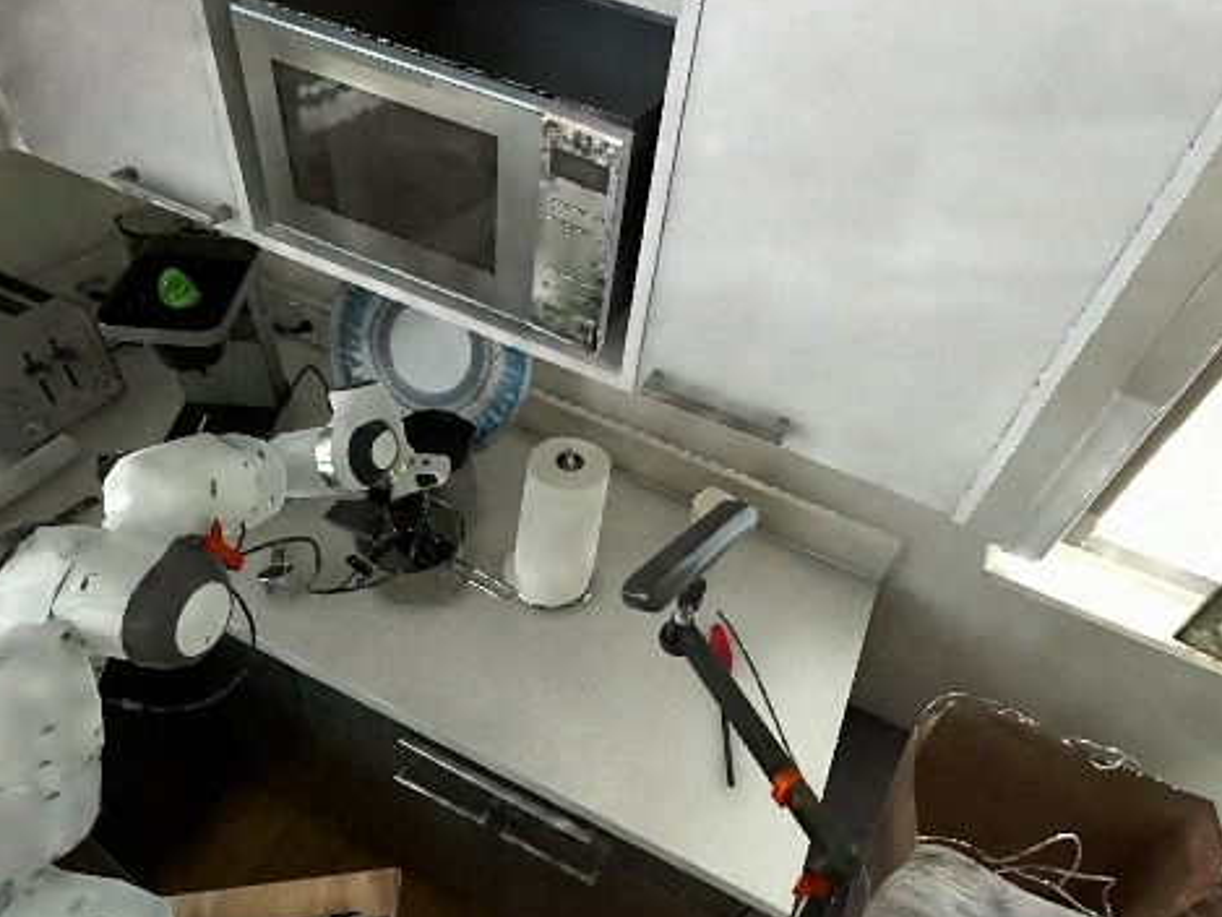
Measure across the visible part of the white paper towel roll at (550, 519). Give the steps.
Actual size ~ 12.2 cm
Opposite edges: (521, 512), (598, 531)
Apparent size = sqrt((598 - 521)**2 + (531 - 512)**2) = 79 px
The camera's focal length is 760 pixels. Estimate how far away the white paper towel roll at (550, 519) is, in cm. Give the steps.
Distance = focal length * actual size / apparent size = 760 * 12.2 / 79 = 117.4 cm
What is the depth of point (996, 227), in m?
0.655
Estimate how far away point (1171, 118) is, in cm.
56.1
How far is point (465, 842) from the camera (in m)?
1.457
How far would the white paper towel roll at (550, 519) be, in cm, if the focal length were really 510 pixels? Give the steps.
Distance = focal length * actual size / apparent size = 510 * 12.2 / 79 = 78.8 cm
